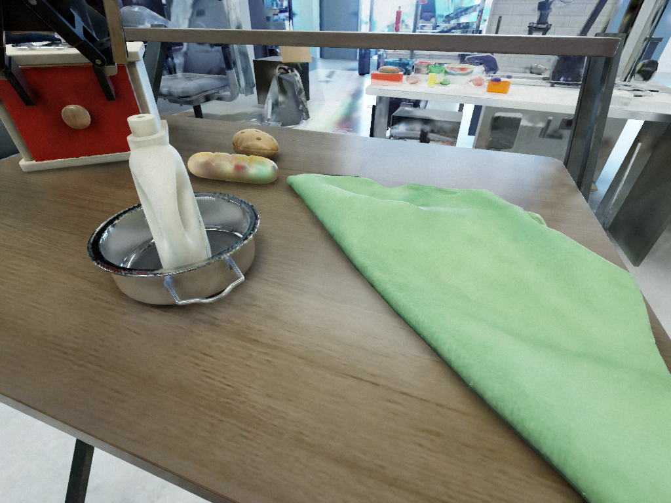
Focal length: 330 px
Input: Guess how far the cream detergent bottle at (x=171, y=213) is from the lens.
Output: ~171 mm
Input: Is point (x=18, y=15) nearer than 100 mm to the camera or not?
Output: No
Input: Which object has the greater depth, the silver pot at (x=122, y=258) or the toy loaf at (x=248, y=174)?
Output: The toy loaf
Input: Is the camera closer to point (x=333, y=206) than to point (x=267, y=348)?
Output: No
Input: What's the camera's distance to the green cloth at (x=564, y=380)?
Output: ~147 mm
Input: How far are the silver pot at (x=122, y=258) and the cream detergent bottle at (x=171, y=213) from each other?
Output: ~81 mm
